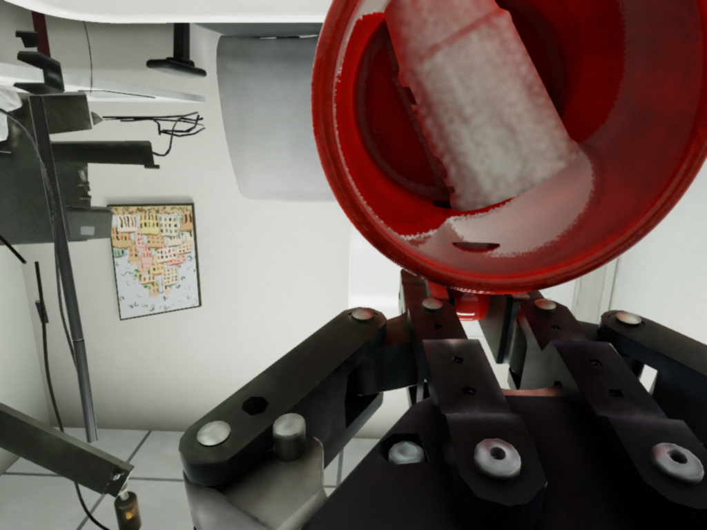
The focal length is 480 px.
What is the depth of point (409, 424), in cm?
8.8
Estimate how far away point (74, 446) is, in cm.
56.0
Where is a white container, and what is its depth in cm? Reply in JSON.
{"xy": [489, 136], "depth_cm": 14.4}
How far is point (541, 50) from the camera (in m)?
0.173
